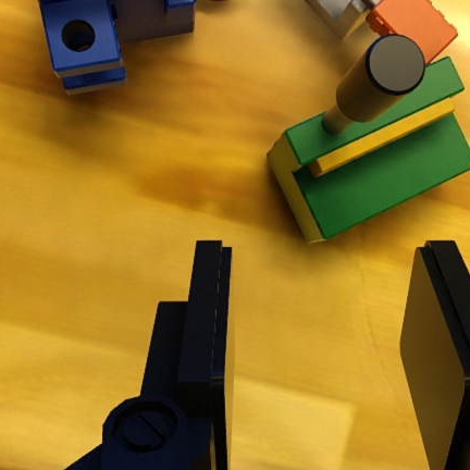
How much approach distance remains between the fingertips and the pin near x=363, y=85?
approximately 7.4 cm
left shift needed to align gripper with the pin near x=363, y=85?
nope
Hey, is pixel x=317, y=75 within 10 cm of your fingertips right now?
nope
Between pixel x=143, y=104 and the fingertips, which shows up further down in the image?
the fingertips
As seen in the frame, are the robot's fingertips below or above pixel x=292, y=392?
above
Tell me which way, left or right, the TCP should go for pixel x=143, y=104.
left
